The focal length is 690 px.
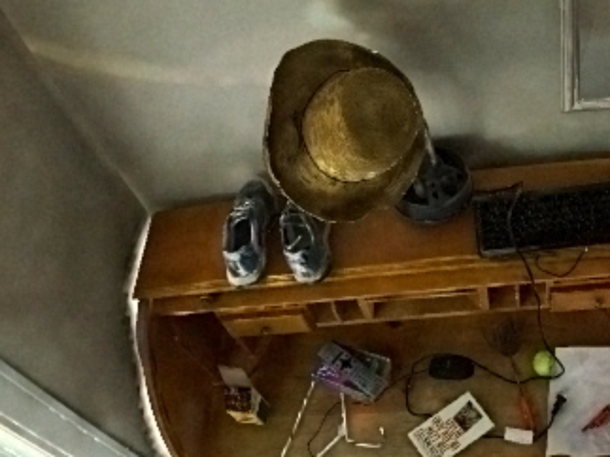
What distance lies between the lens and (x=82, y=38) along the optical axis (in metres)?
1.278

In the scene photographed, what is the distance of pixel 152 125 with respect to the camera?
146.7cm

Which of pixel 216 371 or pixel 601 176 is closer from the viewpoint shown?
pixel 601 176

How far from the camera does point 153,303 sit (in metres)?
1.539

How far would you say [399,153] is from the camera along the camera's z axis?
41.47 inches

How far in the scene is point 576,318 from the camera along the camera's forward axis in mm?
1608

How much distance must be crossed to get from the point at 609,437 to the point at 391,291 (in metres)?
0.612

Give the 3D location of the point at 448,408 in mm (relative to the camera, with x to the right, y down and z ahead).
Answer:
(333, 417, 1546)

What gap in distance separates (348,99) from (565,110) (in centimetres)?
53.4

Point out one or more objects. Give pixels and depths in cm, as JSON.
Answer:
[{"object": "black keyboard", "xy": [535, 231], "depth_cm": 127.6}, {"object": "hat", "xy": [344, 167], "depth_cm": 104.3}, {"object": "white paper", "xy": [599, 374], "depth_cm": 149.5}]

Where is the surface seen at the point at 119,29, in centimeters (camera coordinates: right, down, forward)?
(-35.2, -38.3, 125.7)

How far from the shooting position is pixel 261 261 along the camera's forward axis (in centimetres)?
141.6

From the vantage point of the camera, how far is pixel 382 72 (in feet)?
3.431

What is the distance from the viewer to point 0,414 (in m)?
1.098

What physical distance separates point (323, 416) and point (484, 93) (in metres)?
0.861

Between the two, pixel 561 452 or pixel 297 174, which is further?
pixel 561 452

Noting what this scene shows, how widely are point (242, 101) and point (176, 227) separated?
14.47 inches

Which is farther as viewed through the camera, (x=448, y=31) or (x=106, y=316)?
(x=106, y=316)
